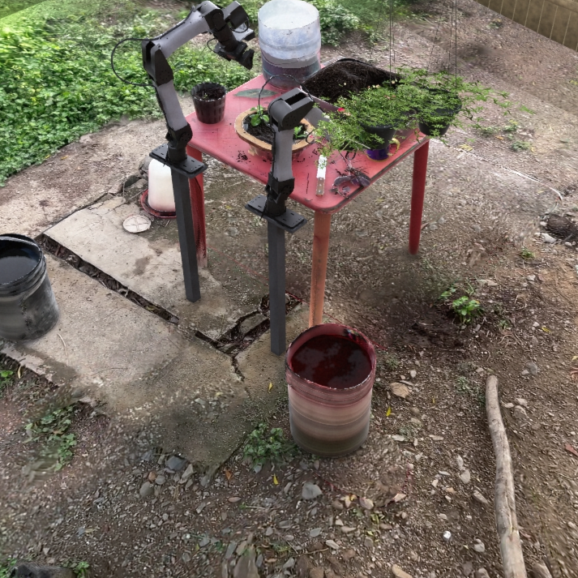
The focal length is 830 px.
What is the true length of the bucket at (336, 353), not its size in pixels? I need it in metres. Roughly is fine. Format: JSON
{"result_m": 0.5}

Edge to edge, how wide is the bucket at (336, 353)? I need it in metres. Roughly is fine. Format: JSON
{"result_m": 0.3}

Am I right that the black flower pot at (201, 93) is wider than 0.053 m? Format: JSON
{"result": true}

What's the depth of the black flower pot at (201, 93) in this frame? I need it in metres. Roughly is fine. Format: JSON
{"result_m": 3.2}

